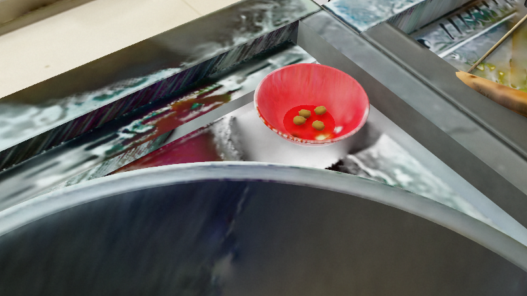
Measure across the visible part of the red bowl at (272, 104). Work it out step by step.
Actual size ~ 14.6 cm
Edge pixels: (254, 105), (370, 105)
Size in the image = 370 - 254 = 116 px
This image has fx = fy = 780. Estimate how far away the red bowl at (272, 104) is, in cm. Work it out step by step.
Depth = focal length * actual size / size in the image = 780 * 14.6 / 116 = 98.2 cm
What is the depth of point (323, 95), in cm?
103.9
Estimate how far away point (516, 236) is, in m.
0.900
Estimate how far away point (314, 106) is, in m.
1.034
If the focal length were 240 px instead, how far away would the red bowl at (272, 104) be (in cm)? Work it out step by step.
Depth = focal length * actual size / size in the image = 240 * 14.6 / 116 = 30.2 cm
